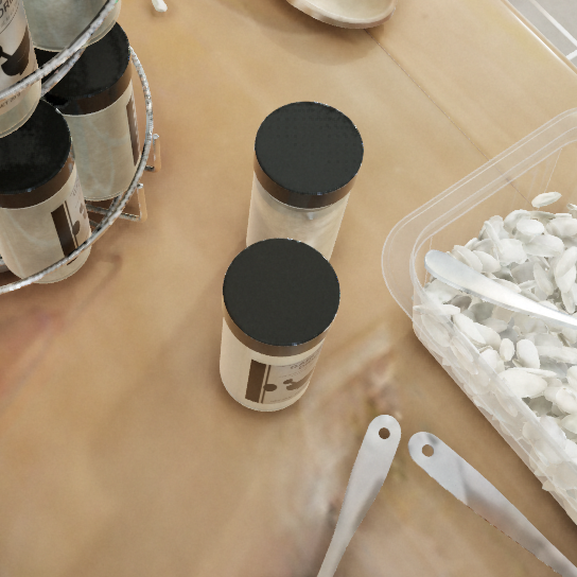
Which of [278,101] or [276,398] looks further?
[278,101]

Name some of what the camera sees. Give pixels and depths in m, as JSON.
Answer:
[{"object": "pumpkin seeds", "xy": [571, 258], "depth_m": 0.434}]

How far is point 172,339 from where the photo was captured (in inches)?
17.35

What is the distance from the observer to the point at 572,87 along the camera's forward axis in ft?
1.706

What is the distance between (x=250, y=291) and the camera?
0.356 m

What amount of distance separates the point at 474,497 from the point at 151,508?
0.449ft

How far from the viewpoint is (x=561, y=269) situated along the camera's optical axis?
0.433 meters

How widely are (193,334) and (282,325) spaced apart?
0.101 meters

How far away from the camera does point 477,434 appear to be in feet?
1.431

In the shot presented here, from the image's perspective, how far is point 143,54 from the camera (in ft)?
1.655

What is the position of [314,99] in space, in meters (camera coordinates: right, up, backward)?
(0.014, 0.100, -0.502)

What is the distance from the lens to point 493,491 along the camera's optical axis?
14.54 inches

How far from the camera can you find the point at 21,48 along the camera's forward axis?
0.286 meters

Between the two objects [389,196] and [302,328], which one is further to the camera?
[389,196]

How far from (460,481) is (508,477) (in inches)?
2.73

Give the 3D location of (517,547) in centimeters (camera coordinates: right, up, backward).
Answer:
(9.8, -11.1, -41.7)

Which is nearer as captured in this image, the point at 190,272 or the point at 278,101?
the point at 190,272

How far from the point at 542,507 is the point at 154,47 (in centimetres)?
30.2
